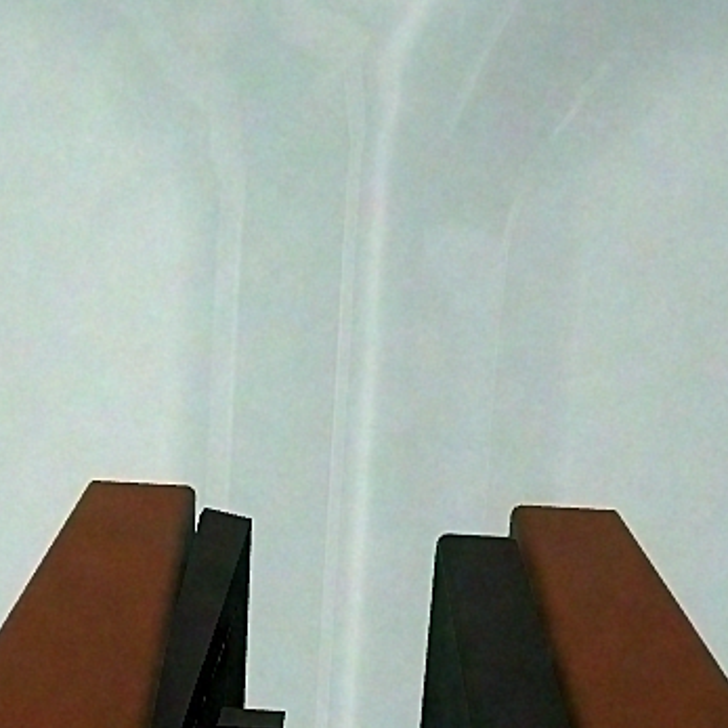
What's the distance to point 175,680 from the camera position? 5.2 cm
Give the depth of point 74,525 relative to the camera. 6.1 cm
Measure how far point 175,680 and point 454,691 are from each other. 1.0 cm
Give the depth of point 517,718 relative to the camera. 5.1 cm
